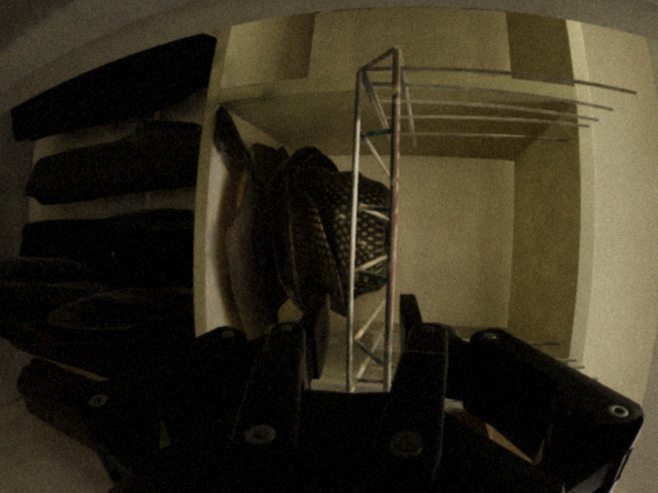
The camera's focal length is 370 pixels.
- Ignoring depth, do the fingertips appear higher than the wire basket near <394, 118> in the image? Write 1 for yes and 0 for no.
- 0.
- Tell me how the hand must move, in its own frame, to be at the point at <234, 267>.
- 16.6cm to the left, 4.1cm down and 24.6cm forward.
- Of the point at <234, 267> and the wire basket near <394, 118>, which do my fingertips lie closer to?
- The wire basket near <394, 118>.
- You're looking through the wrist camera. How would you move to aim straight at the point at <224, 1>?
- 7.2cm to the left and 15.5cm up.
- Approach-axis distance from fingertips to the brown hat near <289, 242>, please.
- About 24.2cm.
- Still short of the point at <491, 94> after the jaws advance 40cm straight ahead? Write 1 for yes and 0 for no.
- 0
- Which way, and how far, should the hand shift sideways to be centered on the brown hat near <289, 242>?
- 9.5cm to the left.
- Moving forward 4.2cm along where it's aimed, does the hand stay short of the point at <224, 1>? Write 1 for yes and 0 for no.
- 0
